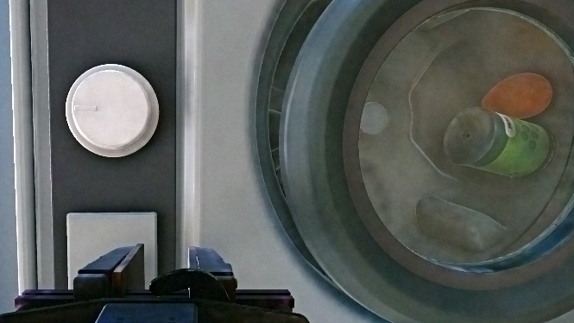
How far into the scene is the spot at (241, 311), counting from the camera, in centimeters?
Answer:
Looks like 12.8 cm.
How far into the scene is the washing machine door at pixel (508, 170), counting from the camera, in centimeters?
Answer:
Looks like 27.9 cm.
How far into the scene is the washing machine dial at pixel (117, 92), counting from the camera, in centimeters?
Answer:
Looks like 20.4 cm.
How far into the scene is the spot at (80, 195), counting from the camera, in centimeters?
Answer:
Looks like 21.6 cm.
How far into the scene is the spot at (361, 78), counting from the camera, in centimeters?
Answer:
Looks like 23.9 cm.
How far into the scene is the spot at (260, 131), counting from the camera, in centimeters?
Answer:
Looks like 26.3 cm.
